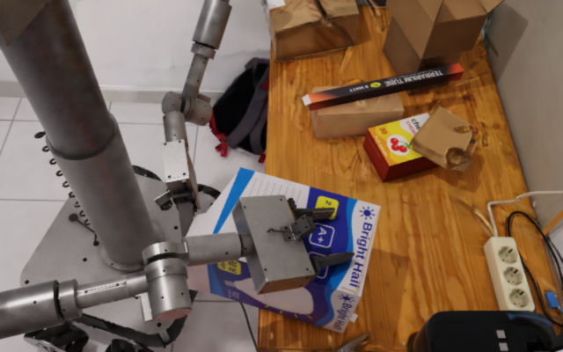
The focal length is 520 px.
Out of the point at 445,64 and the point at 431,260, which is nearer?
the point at 431,260

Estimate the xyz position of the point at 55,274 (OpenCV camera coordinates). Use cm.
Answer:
(-67.7, 29.4, 154.7)

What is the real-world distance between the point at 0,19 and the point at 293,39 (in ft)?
2.52

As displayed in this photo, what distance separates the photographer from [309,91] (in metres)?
1.32

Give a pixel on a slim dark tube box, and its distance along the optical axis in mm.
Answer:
(345, 97), 1164 mm

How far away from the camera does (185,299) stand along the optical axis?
27.06 inches

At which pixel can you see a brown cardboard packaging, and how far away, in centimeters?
(440, 150), 110.8 centimeters

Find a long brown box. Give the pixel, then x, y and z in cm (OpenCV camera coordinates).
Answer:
(386,109), at (24.1, -15.2, 118.0)

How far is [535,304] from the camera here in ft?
3.37

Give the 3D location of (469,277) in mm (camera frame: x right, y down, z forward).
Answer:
(383, 207, 1053)

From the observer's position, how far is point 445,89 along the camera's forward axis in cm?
134.7

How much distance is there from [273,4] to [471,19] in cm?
49.5

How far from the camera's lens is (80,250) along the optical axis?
5.228 ft

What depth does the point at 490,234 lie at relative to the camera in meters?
1.11

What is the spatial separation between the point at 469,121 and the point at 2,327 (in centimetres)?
109.2

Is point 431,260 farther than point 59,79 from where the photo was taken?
Yes

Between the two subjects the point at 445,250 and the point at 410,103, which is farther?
the point at 410,103

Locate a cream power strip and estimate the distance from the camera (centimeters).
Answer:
(509, 288), 100.2 centimeters

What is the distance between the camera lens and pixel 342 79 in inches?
53.17

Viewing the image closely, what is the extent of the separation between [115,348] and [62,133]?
780 millimetres

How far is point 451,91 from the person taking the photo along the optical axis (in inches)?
52.84
